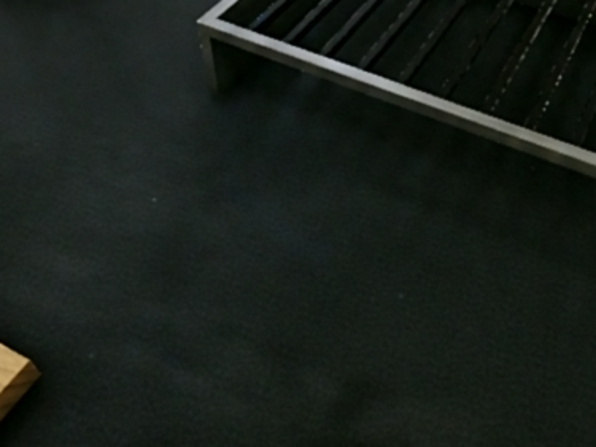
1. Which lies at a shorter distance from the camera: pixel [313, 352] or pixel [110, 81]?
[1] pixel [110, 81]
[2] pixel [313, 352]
2
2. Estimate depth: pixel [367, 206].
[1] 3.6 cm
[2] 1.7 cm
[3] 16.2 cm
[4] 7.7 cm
3
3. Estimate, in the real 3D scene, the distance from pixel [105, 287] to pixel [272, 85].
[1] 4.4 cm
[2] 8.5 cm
2
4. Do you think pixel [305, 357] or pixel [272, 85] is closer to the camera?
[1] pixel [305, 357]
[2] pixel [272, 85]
1
